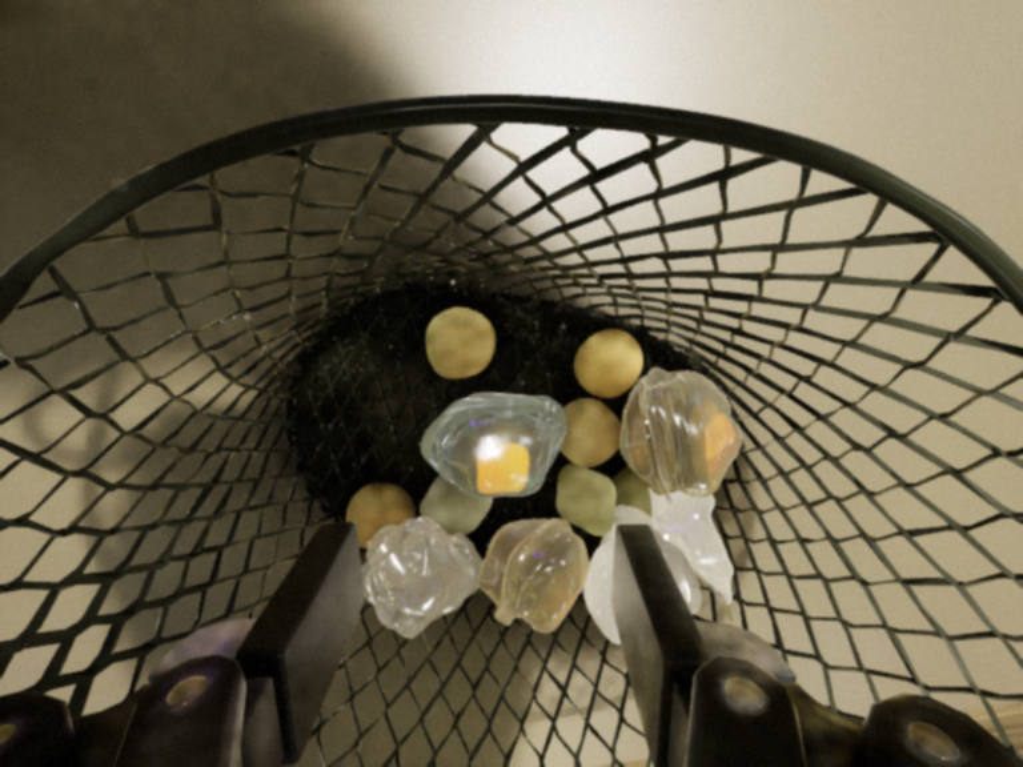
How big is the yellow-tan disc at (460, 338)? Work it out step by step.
Actual size: about 2.4 cm
Edges: (460, 307), (460, 377)
Size in pixels = 377 - 307 = 70 px
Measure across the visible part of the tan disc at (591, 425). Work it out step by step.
Actual size: about 2.5 cm
Edges: (589, 467), (594, 398)
Size in pixels = sqrt((594 - 589)^2 + (467 - 398)^2) = 69 px
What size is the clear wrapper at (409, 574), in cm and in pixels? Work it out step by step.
Actual size: about 3.9 cm
Edges: (368, 601), (467, 537)
Size in pixels = sqrt((467 - 368)^2 + (601 - 537)^2) = 118 px
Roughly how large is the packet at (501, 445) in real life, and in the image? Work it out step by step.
Actual size: about 4.8 cm
Edges: (420, 445), (561, 445)
Size in pixels = 561 - 420 = 141 px
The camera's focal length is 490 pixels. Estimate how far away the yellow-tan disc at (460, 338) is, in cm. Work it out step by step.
Depth = focal length * actual size / size in pixels = 490 * 2.4 / 70 = 16.8 cm
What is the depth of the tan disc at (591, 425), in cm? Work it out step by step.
Depth = focal length * actual size / size in pixels = 490 * 2.5 / 69 = 17.8 cm
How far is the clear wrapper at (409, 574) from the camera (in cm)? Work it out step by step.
Depth = focal length * actual size / size in pixels = 490 * 3.9 / 118 = 16.2 cm
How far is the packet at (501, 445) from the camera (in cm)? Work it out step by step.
Depth = focal length * actual size / size in pixels = 490 * 4.8 / 141 = 16.7 cm
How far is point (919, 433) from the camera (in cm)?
18.4
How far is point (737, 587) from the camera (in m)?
0.157
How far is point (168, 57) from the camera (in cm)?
15.2
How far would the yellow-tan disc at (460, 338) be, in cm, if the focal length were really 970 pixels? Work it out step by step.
Depth = focal length * actual size / size in pixels = 970 * 2.4 / 70 = 33.3 cm
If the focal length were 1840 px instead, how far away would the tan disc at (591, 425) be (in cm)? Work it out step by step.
Depth = focal length * actual size / size in pixels = 1840 * 2.5 / 69 = 66.7 cm
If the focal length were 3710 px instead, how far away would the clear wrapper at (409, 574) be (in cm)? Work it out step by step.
Depth = focal length * actual size / size in pixels = 3710 * 3.9 / 118 = 122.6 cm
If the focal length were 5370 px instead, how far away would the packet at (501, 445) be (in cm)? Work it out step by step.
Depth = focal length * actual size / size in pixels = 5370 * 4.8 / 141 = 182.8 cm
